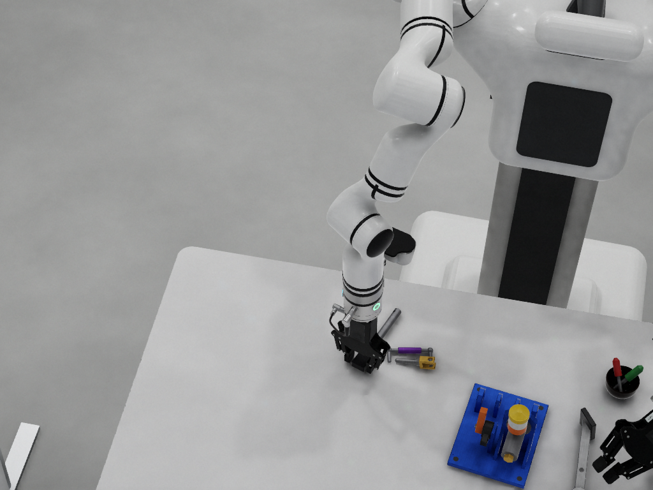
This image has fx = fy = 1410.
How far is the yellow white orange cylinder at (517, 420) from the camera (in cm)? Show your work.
Real size ~ 4.6 cm
Endpoints: (517, 435), (519, 404)
Size in the image = sqrt((519 - 517)**2 + (435 - 404)**2) = 31 px
Distance = focal length * real size / size in the image = 1410 * 4.6 / 31 = 209.2 cm
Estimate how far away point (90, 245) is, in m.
3.28
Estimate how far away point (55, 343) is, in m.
3.10
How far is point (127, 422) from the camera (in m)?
2.10
